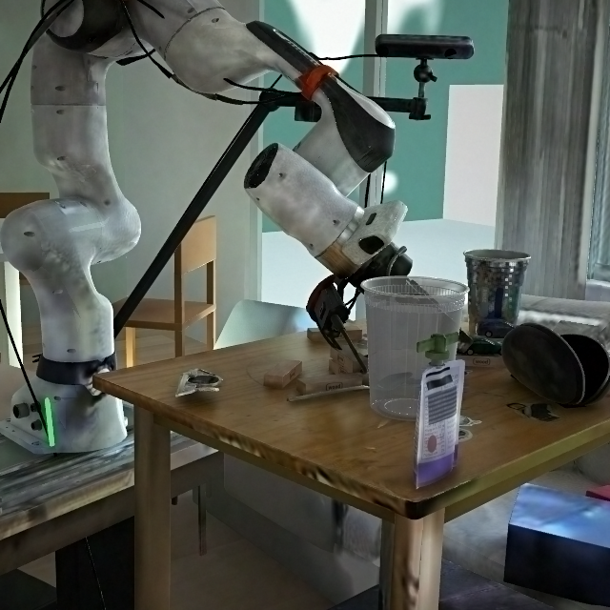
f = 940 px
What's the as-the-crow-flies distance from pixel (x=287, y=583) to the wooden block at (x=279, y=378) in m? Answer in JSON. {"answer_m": 1.57}
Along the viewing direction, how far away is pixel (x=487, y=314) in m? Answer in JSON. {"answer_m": 1.35}
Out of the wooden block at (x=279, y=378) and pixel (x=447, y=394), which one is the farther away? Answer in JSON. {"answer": "wooden block at (x=279, y=378)"}
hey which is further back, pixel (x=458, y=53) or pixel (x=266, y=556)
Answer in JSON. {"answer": "pixel (x=266, y=556)"}
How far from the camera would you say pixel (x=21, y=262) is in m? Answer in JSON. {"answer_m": 1.35}
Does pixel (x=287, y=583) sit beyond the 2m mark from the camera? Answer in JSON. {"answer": true}
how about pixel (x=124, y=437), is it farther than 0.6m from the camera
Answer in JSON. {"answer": true}
